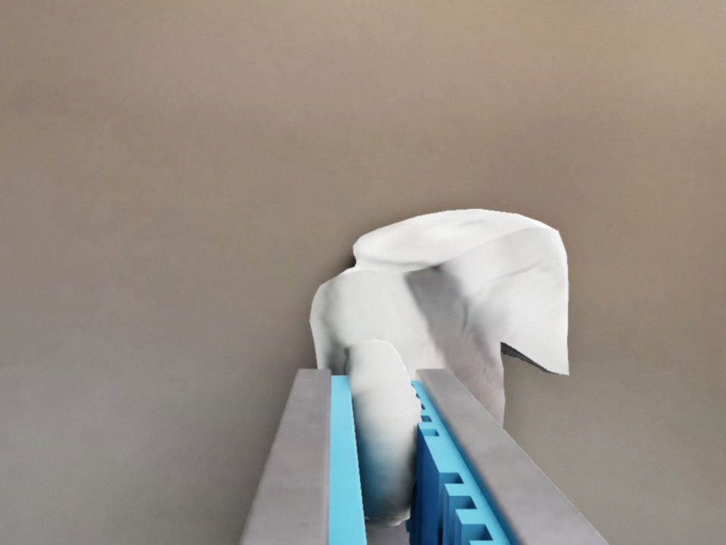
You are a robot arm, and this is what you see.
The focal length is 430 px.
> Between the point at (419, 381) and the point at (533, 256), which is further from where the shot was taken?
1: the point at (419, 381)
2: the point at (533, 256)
2
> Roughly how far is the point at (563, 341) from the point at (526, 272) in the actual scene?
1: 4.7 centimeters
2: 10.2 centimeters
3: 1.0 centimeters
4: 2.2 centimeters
4
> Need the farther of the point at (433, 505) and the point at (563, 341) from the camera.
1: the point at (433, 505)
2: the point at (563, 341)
2
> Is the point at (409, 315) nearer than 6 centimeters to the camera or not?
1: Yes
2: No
2
